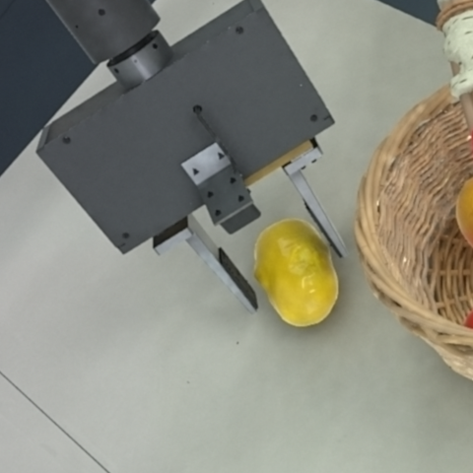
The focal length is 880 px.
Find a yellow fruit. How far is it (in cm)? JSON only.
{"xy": [282, 254], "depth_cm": 58.5}
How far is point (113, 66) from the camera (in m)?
0.501
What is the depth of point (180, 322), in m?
0.645
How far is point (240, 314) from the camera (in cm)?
63.2
